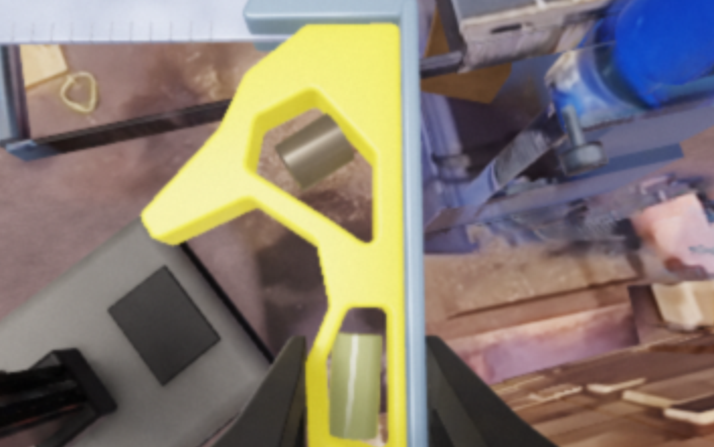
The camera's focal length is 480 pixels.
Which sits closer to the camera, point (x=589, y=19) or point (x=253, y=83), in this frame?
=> point (x=253, y=83)
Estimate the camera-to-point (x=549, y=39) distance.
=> 17.2 inches
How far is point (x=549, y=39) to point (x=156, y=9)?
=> 15.8 inches
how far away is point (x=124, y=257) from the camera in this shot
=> 39.0 inches
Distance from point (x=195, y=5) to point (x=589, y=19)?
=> 15.7 inches
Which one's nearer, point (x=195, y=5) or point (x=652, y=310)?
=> point (x=195, y=5)
